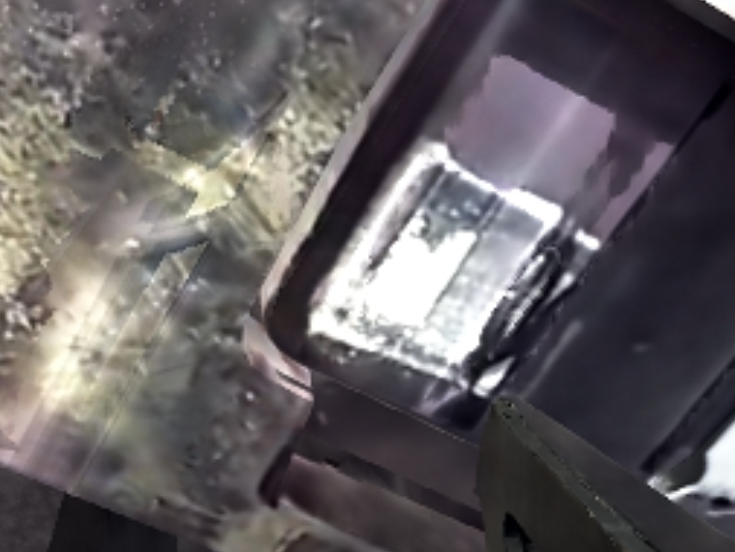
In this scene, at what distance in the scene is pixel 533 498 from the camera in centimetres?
8.7

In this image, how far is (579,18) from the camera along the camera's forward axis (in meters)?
0.256

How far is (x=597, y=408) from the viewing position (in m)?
0.327

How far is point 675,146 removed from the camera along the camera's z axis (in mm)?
282

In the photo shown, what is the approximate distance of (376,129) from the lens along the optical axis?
0.267 m

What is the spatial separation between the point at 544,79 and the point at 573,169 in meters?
0.035

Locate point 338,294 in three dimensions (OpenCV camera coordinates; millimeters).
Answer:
(-12, 6, 287)

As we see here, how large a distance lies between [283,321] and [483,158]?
9.3 cm

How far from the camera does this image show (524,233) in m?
0.288

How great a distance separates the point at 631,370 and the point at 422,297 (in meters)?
0.088

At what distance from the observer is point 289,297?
28.6 centimetres

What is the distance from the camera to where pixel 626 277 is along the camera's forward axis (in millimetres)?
303

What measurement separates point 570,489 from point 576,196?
219 mm

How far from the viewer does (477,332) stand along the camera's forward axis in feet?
1.007

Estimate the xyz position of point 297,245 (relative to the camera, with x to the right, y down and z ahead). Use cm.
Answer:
(-2.6, -1.2, 28.5)

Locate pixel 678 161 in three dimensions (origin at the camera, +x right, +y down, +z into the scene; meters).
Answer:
(0.104, -0.041, 0.285)
